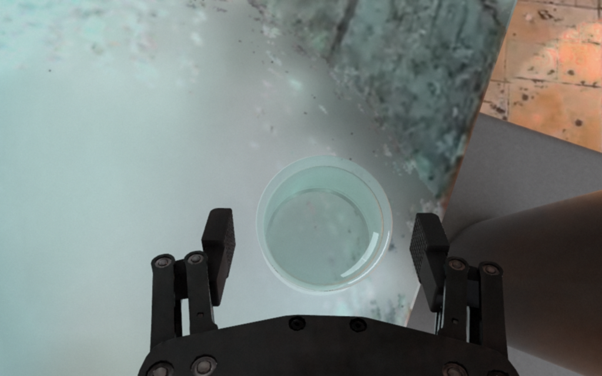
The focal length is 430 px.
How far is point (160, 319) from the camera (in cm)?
12.0
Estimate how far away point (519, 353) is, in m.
0.605
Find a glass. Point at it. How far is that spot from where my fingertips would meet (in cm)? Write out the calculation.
Where the fingertips would meet: pixel (323, 232), depth ≈ 16.5 cm
Glass: pixel (323, 210), depth ≈ 16.3 cm
Ahead = object depth - fingertip depth = 16.3 - 16.5 = -0.2 cm
Right of the fingertips ≈ 0.0 cm
Down from the fingertips ≈ -0.8 cm
Total distance = √(ahead² + right² + down²) = √((-0.2)² + 0.0² + (-0.8)²) = 0.8 cm
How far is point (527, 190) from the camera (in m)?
0.646
